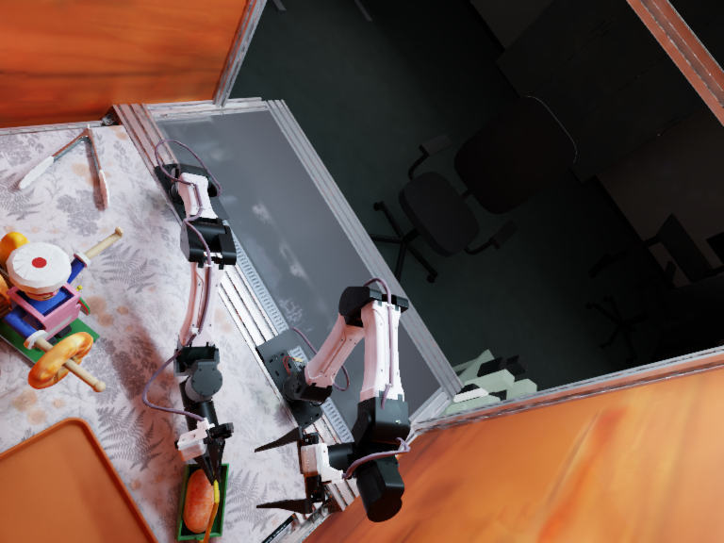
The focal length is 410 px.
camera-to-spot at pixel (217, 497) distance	76.6 centimetres.
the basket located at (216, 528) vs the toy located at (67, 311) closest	The toy.
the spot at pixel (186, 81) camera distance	123.7 centimetres.
